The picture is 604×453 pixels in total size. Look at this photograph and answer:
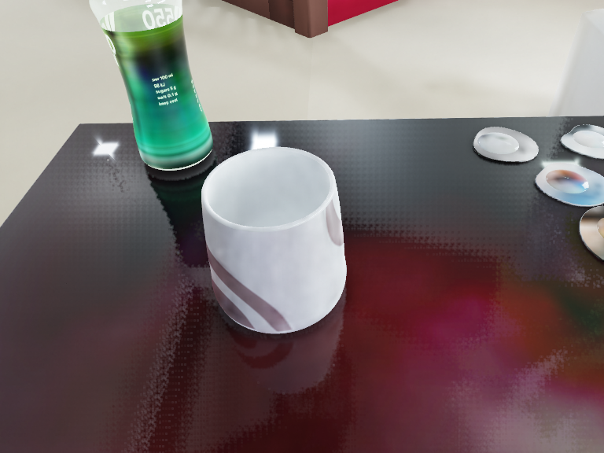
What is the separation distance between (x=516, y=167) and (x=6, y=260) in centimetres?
45.1

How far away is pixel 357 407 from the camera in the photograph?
0.898ft

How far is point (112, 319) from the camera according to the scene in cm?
33.0

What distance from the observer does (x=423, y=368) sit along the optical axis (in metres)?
0.290

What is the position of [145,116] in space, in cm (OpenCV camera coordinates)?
(-14.0, -9.9, 42.0)

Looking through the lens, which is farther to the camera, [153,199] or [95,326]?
[153,199]

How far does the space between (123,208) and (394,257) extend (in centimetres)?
24.4

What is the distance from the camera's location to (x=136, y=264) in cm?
36.9

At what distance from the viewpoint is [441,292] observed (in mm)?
333

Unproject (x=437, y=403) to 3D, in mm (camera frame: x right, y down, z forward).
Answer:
(79, 103, 273)

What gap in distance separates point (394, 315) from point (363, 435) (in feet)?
0.281

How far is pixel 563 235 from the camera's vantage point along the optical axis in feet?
1.208

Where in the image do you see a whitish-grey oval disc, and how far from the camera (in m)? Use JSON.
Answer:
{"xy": [515, 141], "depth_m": 0.461}

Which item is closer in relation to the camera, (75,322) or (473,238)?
(75,322)

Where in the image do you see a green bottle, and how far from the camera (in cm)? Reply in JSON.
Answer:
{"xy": [175, 132], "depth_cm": 43.0}

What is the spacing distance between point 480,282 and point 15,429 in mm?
314

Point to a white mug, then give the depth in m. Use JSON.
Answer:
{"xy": [267, 279], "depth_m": 0.277}

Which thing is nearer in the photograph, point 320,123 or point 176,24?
point 176,24

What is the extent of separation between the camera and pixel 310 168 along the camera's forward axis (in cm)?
31.8

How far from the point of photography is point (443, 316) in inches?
12.51

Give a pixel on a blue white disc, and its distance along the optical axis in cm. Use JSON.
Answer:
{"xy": [558, 186], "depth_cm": 40.7}
